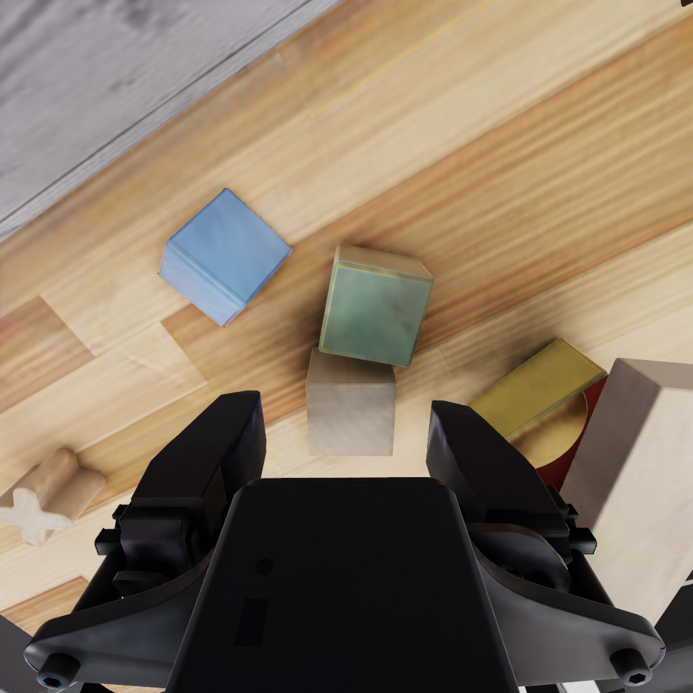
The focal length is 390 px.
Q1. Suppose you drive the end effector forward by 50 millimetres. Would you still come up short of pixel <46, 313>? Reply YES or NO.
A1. NO

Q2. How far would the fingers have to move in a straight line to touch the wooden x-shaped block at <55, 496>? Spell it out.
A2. one hundred thirty-one millimetres

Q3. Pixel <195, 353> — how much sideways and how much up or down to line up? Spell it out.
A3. fifty-nine millimetres to the left; seven millimetres up

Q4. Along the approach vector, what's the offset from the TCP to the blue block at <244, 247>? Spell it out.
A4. twenty-seven millimetres

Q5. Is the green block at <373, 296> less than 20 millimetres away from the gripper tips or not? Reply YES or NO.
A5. NO

